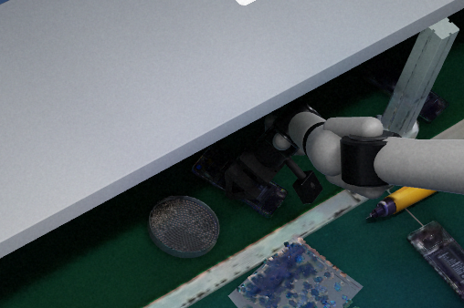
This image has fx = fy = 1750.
Question: will need to grip the round mesh tray at (181, 221), how wide is it
Answer: It's about 0.12 meters across.

Question: How far is the blotchy square sheet at (283, 287) located from the upright post at (439, 34)?
Answer: About 0.49 meters, straight-line.

